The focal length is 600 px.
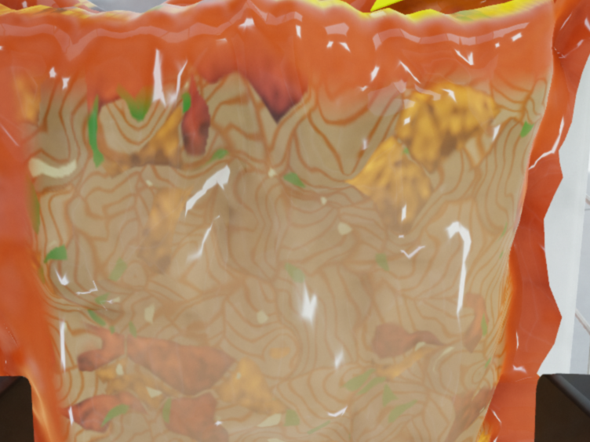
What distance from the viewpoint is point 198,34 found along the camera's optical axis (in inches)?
3.97

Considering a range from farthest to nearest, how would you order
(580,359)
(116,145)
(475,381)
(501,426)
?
1. (580,359)
2. (501,426)
3. (475,381)
4. (116,145)

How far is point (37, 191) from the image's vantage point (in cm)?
10.6

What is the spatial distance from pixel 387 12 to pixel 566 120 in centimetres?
4.9

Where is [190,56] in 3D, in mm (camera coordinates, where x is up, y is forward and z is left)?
(27, 100, 17)

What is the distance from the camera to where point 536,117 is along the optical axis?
0.366 ft

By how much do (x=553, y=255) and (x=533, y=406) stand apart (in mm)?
75

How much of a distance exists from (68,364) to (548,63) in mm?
107

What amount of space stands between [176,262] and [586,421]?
70 mm

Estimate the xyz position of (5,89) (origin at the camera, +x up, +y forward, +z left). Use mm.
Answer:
(22, 102, 49)

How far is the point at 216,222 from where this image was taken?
108mm

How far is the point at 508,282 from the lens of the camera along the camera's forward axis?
0.13m

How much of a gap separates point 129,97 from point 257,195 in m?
0.03

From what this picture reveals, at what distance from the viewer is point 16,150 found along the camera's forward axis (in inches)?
4.18

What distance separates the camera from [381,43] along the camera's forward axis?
4.12 inches

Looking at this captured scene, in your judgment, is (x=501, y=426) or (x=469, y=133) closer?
(x=469, y=133)

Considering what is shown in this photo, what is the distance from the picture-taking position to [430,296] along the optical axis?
114 mm

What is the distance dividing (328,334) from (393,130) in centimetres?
4.2

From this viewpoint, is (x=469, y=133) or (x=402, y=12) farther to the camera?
(x=402, y=12)

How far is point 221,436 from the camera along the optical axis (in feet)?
0.41

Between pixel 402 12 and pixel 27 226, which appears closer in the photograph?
pixel 27 226

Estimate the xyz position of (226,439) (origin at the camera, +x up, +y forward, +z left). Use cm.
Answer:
(-4.6, 12.6, 1.4)

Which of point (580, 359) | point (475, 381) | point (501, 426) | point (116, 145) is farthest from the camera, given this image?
point (580, 359)
